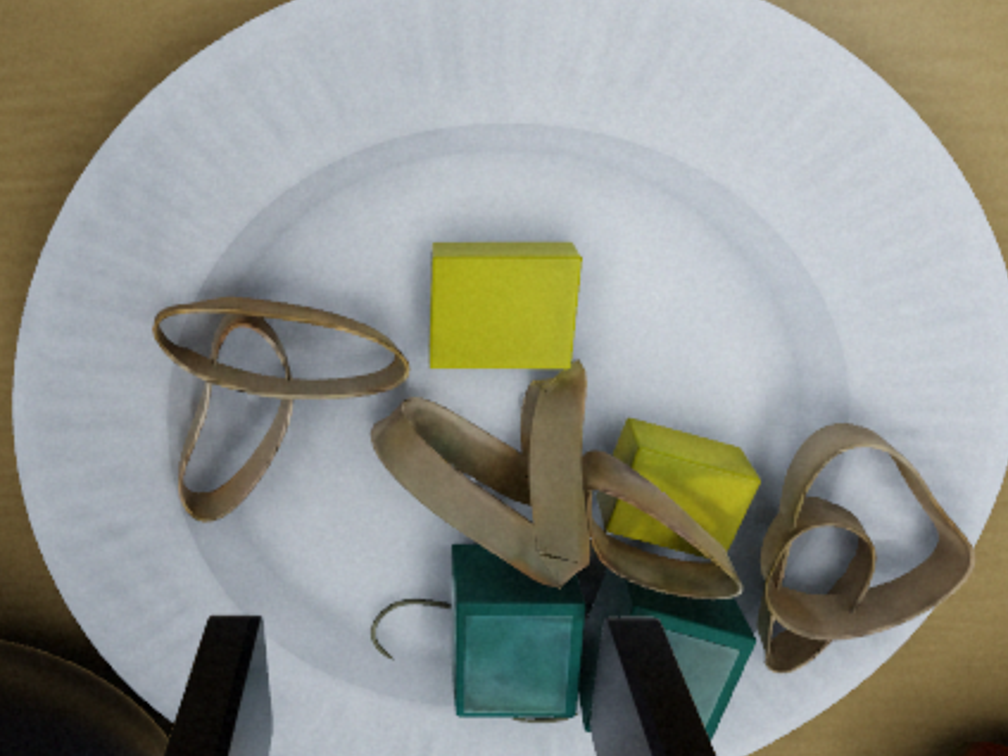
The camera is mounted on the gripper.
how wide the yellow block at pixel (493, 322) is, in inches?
Approximately 1.3 inches
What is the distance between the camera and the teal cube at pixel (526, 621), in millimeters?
Approximately 190 millimeters
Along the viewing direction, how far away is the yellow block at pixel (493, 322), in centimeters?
Approximately 17.2 centimeters
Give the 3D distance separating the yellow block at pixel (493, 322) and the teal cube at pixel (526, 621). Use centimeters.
Approximately 7.6 centimeters
